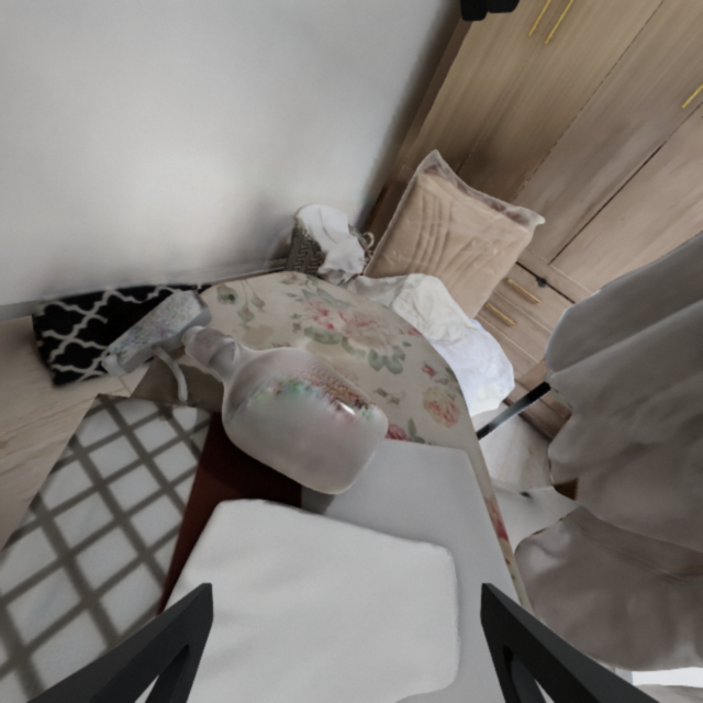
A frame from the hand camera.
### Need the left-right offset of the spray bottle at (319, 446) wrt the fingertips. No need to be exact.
2 centimetres to the left.

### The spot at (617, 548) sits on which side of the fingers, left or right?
Right!

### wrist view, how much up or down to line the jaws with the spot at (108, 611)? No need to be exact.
Estimate: 6 centimetres down.

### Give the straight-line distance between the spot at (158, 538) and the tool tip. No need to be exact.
Roughly 14 centimetres.

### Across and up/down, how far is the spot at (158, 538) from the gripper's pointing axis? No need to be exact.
The gripper should go 12 centimetres to the left and 4 centimetres down.

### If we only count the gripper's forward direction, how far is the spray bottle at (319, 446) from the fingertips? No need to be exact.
Around 10 centimetres to go.

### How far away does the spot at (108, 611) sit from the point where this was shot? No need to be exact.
16 centimetres, roughly.

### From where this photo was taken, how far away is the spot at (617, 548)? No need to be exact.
About 32 centimetres from the camera.

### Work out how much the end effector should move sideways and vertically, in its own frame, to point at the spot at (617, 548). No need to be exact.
The alignment correction needed for the spot at (617, 548) in gripper coordinates is 28 centimetres to the right and 15 centimetres down.

